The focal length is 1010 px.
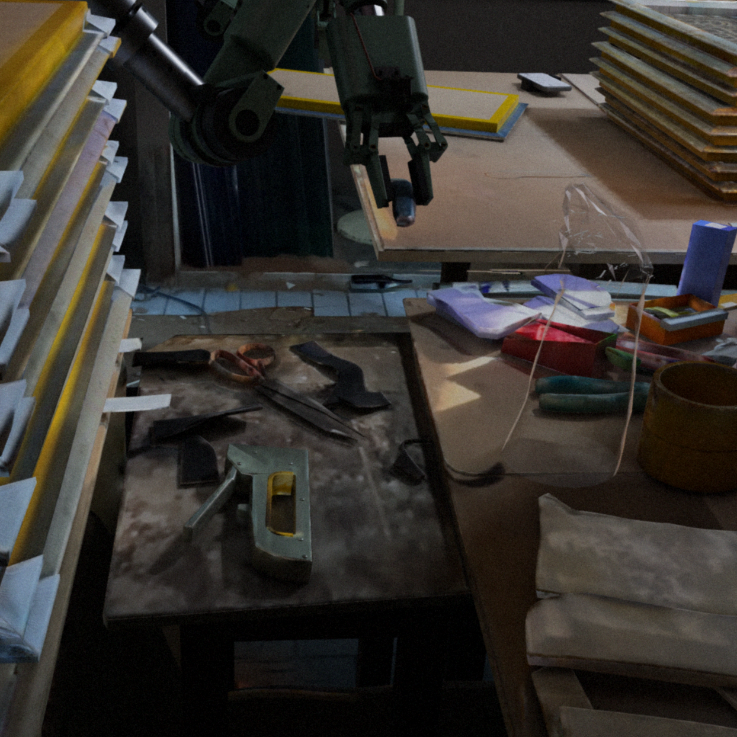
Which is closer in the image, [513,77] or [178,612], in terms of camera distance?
[178,612]

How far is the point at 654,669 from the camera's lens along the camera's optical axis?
2.043 feet

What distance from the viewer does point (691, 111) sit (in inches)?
58.43

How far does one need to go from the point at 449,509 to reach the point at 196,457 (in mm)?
222

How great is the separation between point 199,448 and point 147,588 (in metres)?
0.182

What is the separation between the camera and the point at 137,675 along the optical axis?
2.871 feet

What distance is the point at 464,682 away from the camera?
1.072 metres

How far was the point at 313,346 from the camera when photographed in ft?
3.549

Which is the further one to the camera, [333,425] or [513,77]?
[513,77]

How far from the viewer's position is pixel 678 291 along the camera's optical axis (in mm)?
1178

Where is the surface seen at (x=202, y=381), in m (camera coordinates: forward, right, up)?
(1.002, -0.165, -0.013)

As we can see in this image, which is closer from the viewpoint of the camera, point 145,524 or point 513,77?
point 145,524

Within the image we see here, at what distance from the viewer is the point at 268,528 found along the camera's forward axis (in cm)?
75.4

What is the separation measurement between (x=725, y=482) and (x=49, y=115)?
23.45 inches

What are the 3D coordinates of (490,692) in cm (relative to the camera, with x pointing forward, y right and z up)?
(99.6, 12.1, -32.0)

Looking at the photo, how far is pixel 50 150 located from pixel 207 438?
38.6cm

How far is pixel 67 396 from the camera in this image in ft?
2.386
